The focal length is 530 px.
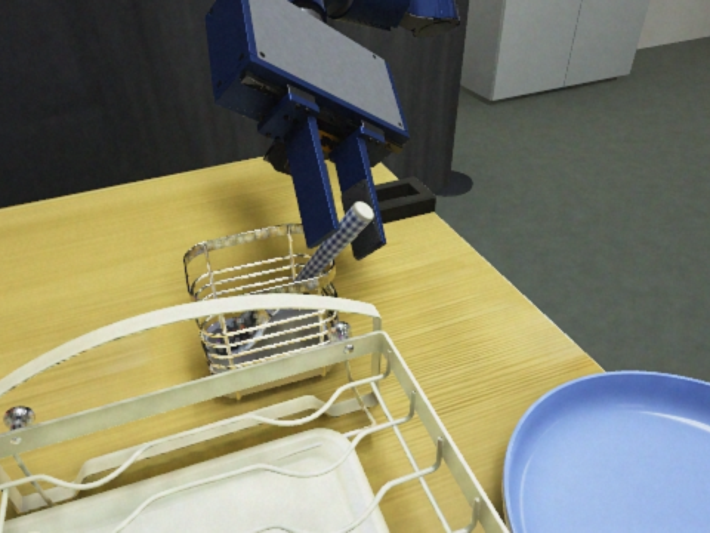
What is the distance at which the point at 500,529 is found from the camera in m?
0.240

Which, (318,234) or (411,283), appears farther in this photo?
(411,283)

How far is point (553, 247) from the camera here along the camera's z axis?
1.853m

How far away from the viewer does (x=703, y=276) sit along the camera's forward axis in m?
1.716

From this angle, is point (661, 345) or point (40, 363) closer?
point (40, 363)

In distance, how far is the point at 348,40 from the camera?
0.424m

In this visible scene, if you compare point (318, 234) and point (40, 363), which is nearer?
point (40, 363)

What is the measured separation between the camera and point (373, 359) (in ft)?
1.223

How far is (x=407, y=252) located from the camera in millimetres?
557

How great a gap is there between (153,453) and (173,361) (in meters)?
0.107

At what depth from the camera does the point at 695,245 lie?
6.071ft

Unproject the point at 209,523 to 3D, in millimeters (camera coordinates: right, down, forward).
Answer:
(-88, 154, 314)

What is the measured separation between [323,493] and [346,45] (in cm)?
32.8

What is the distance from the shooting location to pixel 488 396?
40.5 cm

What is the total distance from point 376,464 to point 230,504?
9.9 centimetres

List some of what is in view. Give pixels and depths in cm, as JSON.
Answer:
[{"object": "white dish rack", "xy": [89, 421], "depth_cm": 29.6}]

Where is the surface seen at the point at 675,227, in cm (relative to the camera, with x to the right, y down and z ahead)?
(110.9, -13.7, 194.0)

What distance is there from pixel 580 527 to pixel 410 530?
98 mm
